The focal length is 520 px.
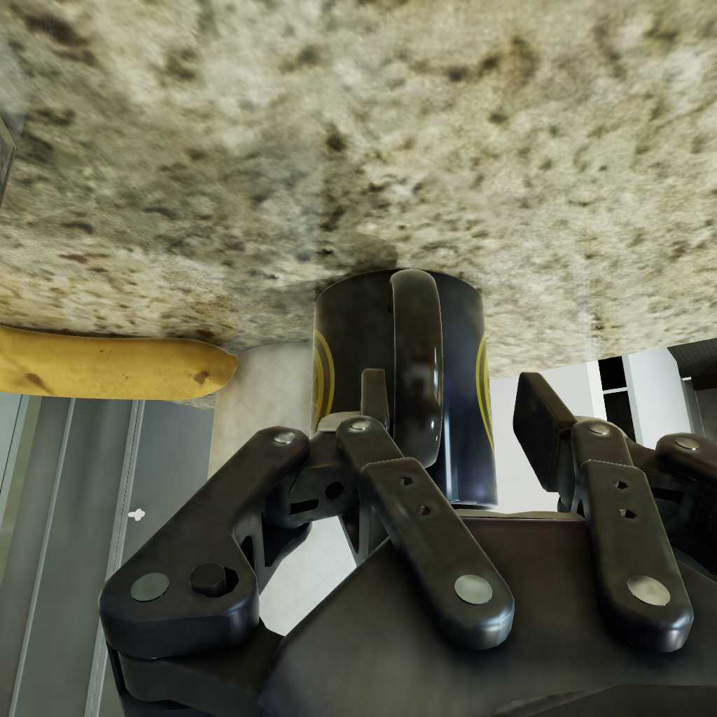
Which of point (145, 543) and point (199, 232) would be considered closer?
point (145, 543)

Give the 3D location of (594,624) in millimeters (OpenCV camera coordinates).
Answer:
(35, 39, 76)

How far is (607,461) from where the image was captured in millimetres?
113

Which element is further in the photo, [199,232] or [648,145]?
[199,232]

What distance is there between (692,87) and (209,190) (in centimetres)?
14.3

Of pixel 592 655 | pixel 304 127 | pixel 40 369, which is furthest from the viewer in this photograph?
pixel 40 369

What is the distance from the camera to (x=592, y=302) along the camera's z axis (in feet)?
0.83

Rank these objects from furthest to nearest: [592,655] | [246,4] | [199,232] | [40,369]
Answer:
[40,369] → [199,232] → [246,4] → [592,655]

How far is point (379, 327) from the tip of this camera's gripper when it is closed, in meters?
0.05

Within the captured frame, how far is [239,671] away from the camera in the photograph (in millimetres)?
76

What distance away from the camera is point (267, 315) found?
0.894 feet

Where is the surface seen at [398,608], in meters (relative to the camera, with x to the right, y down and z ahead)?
(0.006, 0.038, 0.079)

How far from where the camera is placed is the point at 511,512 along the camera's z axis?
1.52 metres

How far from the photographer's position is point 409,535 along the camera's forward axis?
0.278 feet

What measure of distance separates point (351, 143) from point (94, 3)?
0.07m

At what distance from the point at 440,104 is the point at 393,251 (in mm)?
76

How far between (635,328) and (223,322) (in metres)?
0.23

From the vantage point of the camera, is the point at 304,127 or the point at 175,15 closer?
the point at 175,15

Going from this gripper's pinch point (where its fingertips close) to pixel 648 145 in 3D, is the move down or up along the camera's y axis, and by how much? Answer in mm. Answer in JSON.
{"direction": "up", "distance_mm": 75}

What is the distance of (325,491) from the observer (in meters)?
0.12

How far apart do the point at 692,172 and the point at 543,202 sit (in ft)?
0.15

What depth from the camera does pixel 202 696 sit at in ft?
0.25

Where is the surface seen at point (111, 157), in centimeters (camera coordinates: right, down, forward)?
(-7.6, -6.2, 16.0)

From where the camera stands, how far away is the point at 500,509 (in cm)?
154.6

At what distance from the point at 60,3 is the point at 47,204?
8.5 cm

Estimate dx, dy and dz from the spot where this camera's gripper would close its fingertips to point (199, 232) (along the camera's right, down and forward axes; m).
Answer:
(-0.090, -0.060, 0.024)

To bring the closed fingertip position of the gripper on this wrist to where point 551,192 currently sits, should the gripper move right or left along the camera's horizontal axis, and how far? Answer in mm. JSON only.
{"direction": "right", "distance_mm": 35}
